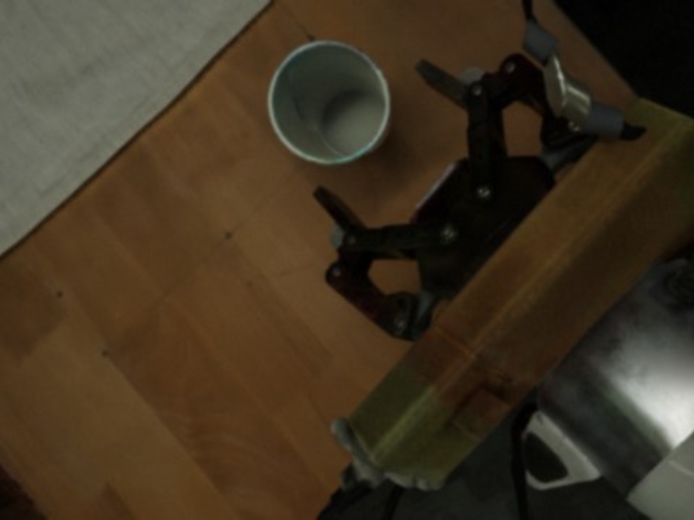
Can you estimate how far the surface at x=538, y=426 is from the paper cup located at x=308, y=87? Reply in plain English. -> From the paper cup located at x=308, y=87 to the surface at x=538, y=426 it is 261 mm.
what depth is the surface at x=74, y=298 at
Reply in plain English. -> Measured from the camera, the surface at x=74, y=298 is 483 mm away.
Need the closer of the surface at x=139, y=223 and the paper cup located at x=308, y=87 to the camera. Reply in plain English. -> Between the surface at x=139, y=223 and the paper cup located at x=308, y=87, the one closer to the camera is the paper cup located at x=308, y=87.
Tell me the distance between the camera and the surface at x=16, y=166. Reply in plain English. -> The distance from the camera to the surface at x=16, y=166 comes out to 482 mm.
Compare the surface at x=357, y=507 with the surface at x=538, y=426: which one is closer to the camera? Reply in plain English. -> Between the surface at x=357, y=507 and the surface at x=538, y=426, the one that comes first in depth is the surface at x=538, y=426.
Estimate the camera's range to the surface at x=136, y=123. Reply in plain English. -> The z-distance from the camera to the surface at x=136, y=123 is 454 mm.
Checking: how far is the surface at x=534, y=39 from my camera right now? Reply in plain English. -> In this image, the depth of the surface at x=534, y=39 is roughly 150 mm.
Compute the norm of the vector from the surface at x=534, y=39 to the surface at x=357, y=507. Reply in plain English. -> Taking depth into account, the surface at x=534, y=39 and the surface at x=357, y=507 are 1366 mm apart.
